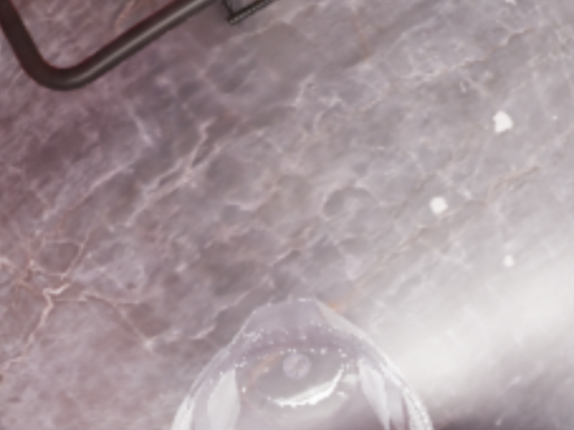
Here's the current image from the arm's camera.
How far away does point (89, 49) sit from the point where this was shot, in m?
0.223 m
What is the distance between the camera and point (479, 368), in m?
0.237 m
Next, the distance between point (6, 163) and point (479, 368). Answer in m.
0.244 m
Say whether point (6, 163) is located less than 0.54 m from the camera that shot this. True or false?
true
Please tell me the depth of point (489, 289) as seen from the camera. Answer in m.
0.234 m
How far apart, point to point, are point (89, 49) and point (137, 206), in m?
0.075 m
Checking: how far is point (350, 259) from my camera right now, in m?
0.232 m
